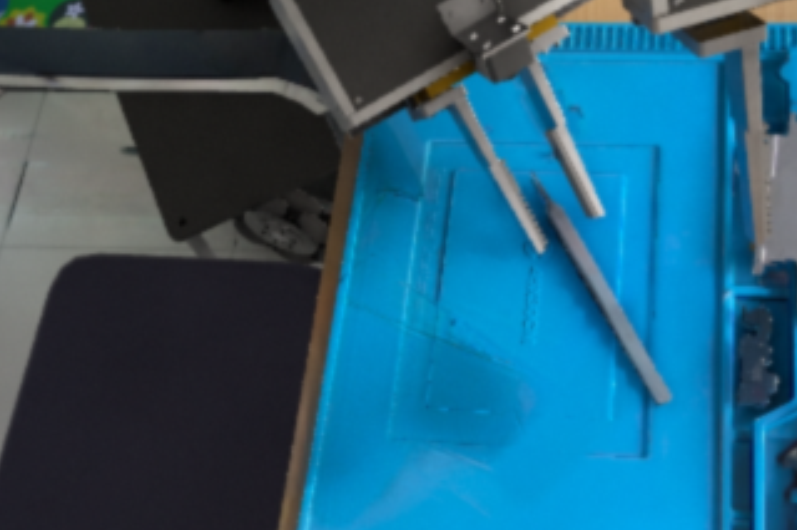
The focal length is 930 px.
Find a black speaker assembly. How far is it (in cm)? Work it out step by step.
Location: (758, 394)
Endpoints: (757, 306), (757, 408)
Span in pixels = 408 - 306 = 102 px
Real span ~ 5.5 cm
Depth = focal length * real span / span in pixels = 930 * 5.5 / 102 = 50.1 cm
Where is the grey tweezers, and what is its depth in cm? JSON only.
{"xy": [623, 329], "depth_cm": 49.9}
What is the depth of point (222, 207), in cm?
105.9
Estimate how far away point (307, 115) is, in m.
1.09
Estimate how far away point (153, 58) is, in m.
0.73
